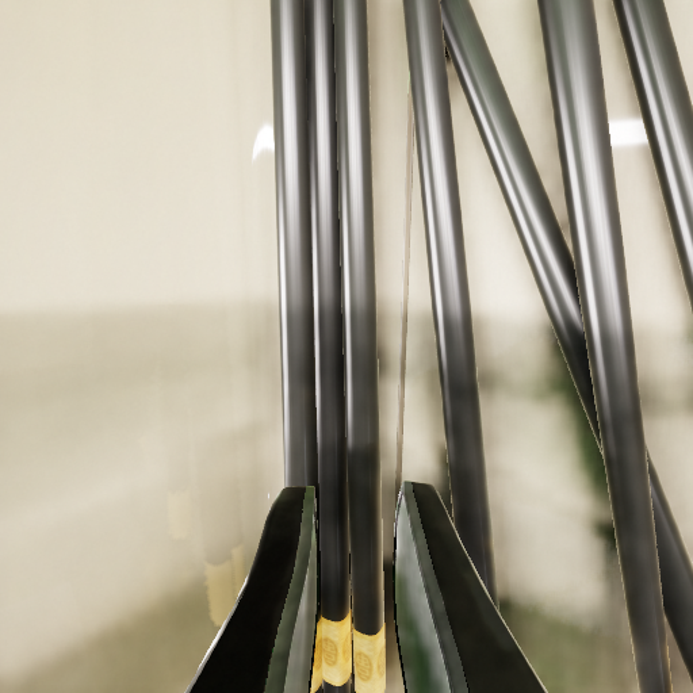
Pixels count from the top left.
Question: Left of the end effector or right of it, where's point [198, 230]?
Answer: The lateral correction needed for point [198, 230] is to the left.

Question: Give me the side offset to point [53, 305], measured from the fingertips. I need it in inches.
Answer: Seen from the wrist camera, point [53, 305] is offset from the fingertips by 1.9 inches left.

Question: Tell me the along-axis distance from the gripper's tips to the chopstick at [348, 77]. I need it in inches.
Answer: Projected onto the approach axis, the distance from the fingertips to the chopstick at [348, 77] comes to 1.5 inches.

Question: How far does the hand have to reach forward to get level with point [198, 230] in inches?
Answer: Looking down the gripper's axis, the fingertips are behind point [198, 230] by 1.5 inches.

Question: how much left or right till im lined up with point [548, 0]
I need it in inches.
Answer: Lining my fingers up with point [548, 0] takes a sideways move of 1.0 inches right.

